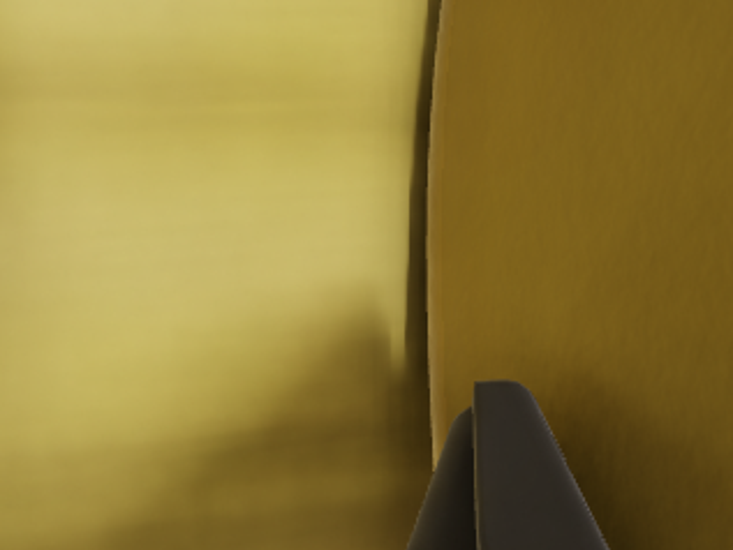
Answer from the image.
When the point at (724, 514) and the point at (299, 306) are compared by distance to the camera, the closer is the point at (724, 514).
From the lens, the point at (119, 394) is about 11.1 centimeters away.
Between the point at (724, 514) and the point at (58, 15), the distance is 5.5 centimeters.
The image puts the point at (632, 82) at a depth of 9.2 centimeters.
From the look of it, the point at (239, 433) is 11.5 centimeters from the camera.
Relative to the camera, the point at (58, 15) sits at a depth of 10.5 centimeters.
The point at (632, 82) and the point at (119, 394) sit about 4.3 centimeters from each other.
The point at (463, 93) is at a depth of 10.8 centimeters.
